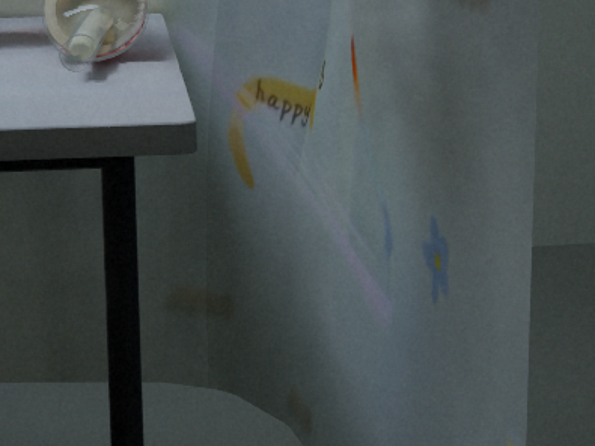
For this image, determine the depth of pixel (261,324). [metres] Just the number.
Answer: 1.81
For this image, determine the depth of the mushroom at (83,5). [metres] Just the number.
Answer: 1.54
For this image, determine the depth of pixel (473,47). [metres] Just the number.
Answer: 1.24
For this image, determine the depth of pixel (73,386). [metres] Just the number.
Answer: 2.81
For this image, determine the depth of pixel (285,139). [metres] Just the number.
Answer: 1.75
